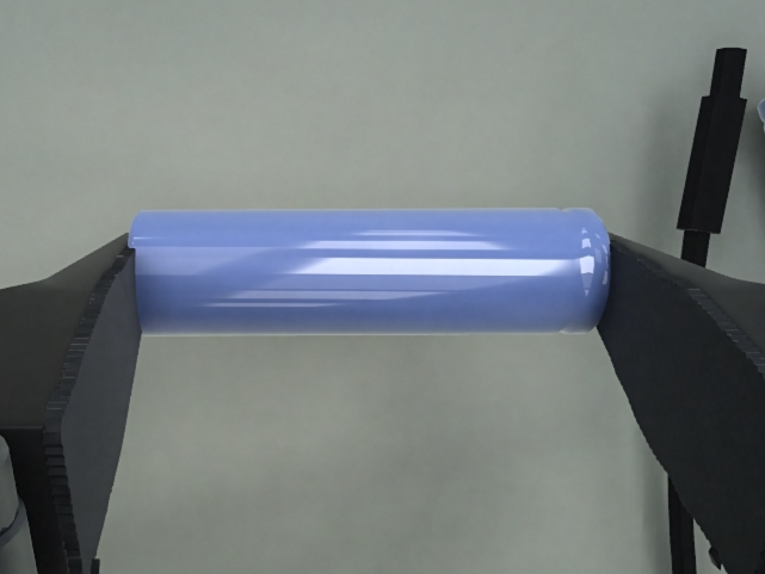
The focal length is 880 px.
**Question:** In tool terms, how much left/right and up/down until the tool tip points at the black cable seen at (710, 141), in metres? Digits only. Use signs: + is left and down.
**Answer:** [-0.070, -0.004]

**Question:** Would the black cable seen at (710, 141) remain out ahead of the end effector after it moves 0.077 m forward?
**Answer:** No

